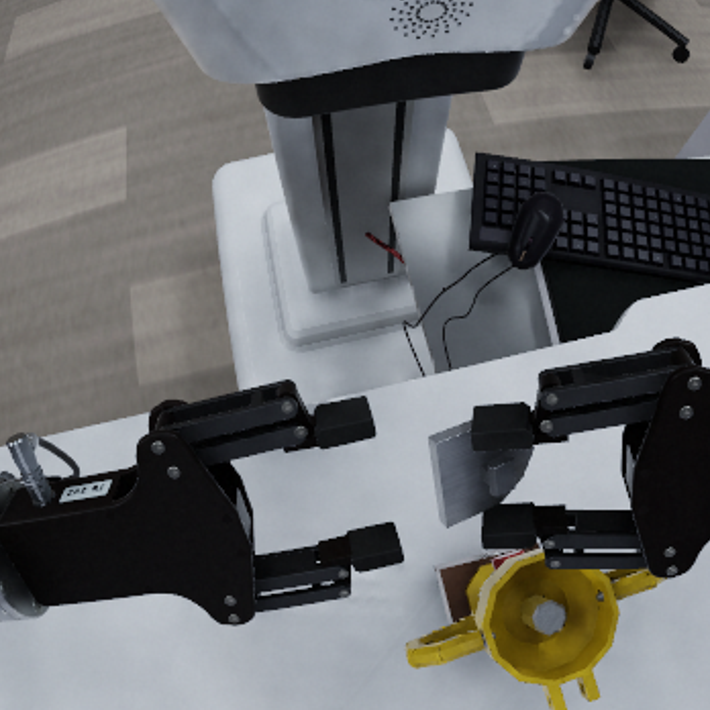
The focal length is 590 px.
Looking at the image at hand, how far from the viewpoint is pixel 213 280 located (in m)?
1.37

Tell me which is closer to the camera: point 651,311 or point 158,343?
point 651,311

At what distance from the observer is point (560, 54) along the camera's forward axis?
1565mm

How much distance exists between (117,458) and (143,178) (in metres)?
1.17

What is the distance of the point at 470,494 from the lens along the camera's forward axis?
0.21m

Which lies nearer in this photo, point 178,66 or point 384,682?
point 384,682

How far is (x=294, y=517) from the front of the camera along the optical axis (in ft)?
1.57

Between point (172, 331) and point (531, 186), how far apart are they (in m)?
0.94

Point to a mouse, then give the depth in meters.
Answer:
[543, 215], 0.605 meters

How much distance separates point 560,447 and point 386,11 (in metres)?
0.38

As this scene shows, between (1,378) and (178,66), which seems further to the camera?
(178,66)

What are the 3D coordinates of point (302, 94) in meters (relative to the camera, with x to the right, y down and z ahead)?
(-0.036, -0.157, 0.339)

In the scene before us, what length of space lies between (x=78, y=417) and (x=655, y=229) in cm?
123.4

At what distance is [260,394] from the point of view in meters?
0.20

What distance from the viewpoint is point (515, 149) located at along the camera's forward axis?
1455mm

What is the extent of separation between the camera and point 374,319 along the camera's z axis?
0.95m

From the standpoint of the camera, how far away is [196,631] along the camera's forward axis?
0.45m

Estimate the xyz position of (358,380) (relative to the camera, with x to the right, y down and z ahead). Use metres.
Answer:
(0.005, 0.041, 0.956)
